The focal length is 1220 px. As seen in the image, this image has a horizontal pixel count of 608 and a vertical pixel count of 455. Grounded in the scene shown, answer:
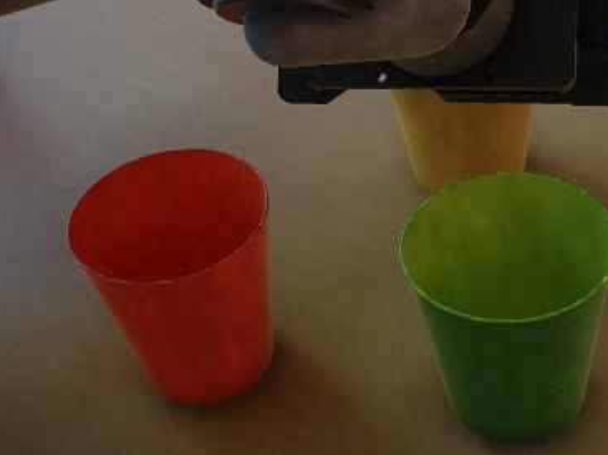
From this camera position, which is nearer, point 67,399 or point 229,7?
point 229,7

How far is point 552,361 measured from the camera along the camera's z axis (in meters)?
0.419

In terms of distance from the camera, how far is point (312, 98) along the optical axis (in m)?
0.489

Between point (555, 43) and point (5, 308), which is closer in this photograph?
point (555, 43)

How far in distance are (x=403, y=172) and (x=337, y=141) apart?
0.144 feet

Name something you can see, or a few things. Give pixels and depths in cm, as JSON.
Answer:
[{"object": "green plastic cup", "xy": [519, 300], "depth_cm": 48.3}, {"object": "red plastic cup", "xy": [151, 263], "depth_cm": 51.4}]

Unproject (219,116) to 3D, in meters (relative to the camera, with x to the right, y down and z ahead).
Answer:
(-0.044, -0.058, 0.645)

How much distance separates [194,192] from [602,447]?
0.623ft

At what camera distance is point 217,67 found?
0.680m

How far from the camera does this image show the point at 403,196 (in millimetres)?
577

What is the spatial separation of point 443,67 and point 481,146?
0.365ft

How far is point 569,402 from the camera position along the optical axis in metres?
0.448

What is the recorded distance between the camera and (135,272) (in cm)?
50.8

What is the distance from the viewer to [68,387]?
1.700 feet

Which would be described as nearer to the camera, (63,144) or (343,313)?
(343,313)

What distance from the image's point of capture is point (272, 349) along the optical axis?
0.512 meters

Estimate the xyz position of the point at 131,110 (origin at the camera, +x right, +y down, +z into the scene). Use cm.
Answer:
(-9.2, -6.3, 66.1)

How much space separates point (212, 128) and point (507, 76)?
9.16 inches
